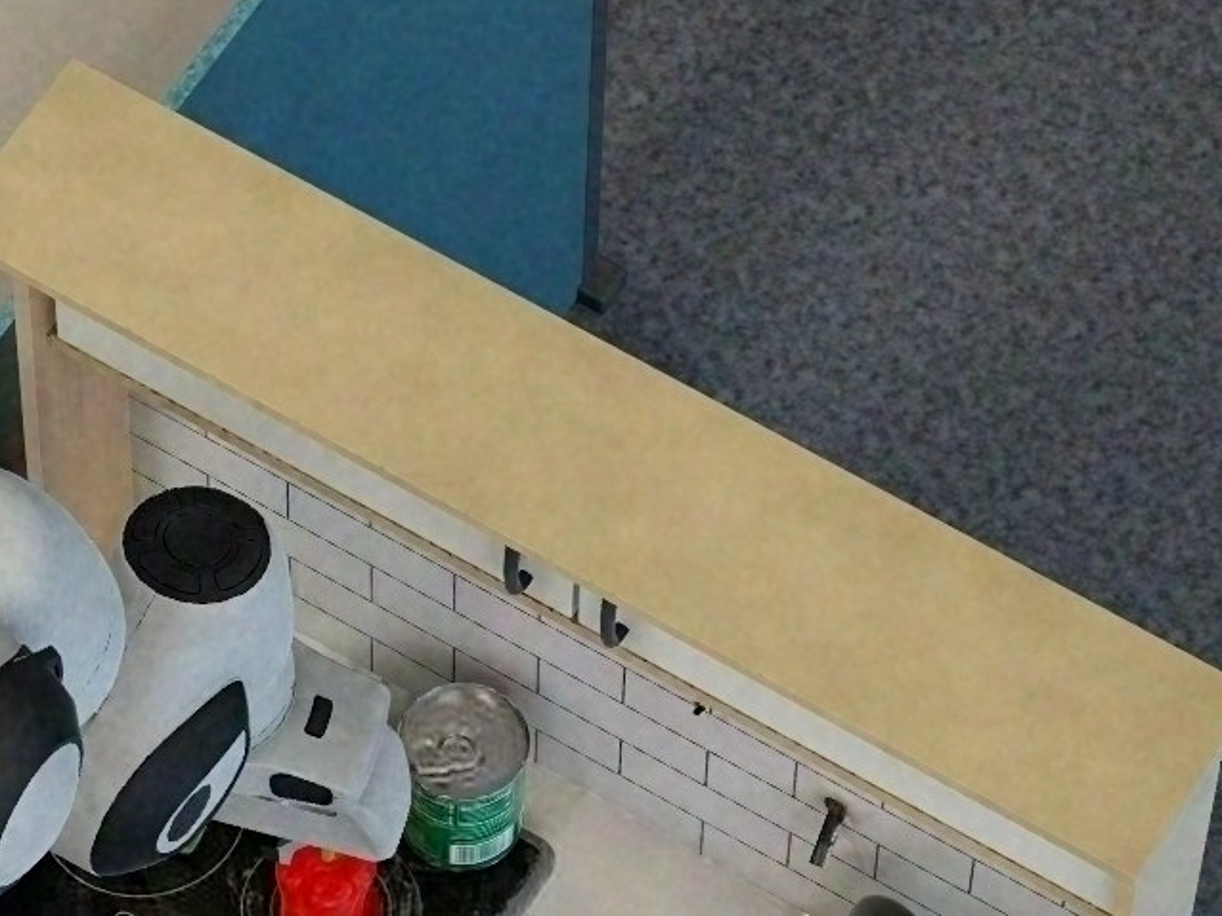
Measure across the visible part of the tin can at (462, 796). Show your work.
Real span ≈ 10.2 cm
Endpoints: (462, 682), (462, 872)
Span in pixels = 872 − 682 = 190 px
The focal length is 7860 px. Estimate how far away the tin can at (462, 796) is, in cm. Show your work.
Distance = focal length × real span / span in pixels = 7860 × 10.2 / 190 = 422.0 cm
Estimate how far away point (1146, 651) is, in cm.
355.1
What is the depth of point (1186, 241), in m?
4.927
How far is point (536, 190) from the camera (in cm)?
471.4
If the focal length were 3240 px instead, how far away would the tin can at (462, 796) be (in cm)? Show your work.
Distance = focal length × real span / span in pixels = 3240 × 10.2 / 190 = 173.9 cm
